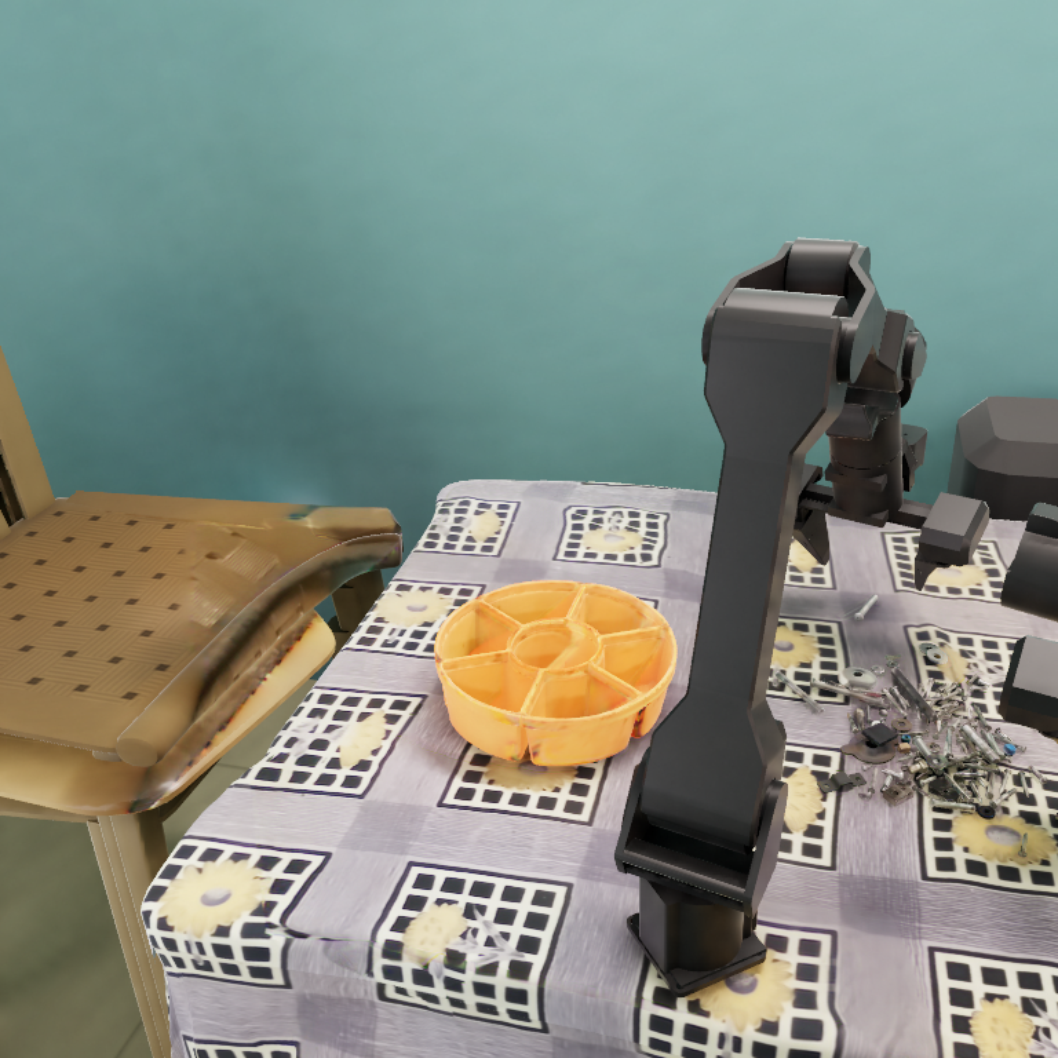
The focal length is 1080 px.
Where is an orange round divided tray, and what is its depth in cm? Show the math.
Position in the image: (554, 635)
Edges: (438, 672), (674, 672)
Size in pixels = 674 − 438 = 236 px
Real size ≈ 18.8 cm
Depth = focal length × real size ÷ size in pixels = 1080 × 18.8 ÷ 236 = 86.0 cm
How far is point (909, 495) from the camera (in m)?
1.53
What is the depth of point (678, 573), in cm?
108.3
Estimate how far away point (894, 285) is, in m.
1.41
